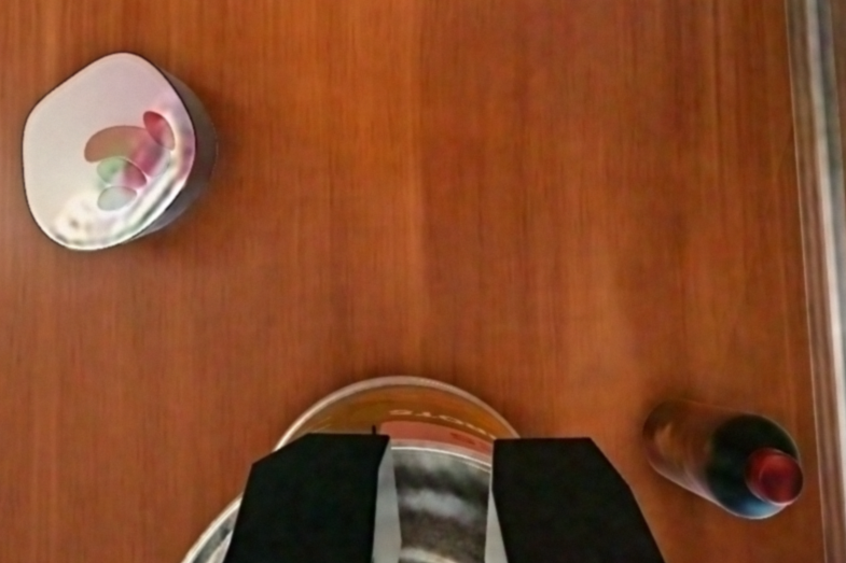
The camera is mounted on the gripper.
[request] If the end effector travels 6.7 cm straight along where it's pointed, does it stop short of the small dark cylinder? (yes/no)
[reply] no
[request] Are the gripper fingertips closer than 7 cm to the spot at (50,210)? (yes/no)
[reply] no
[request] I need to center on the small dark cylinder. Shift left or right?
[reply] From what I can see, right.
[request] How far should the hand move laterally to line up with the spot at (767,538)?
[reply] Looks like 7.5 cm right.
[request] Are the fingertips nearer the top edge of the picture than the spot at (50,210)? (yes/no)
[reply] No.
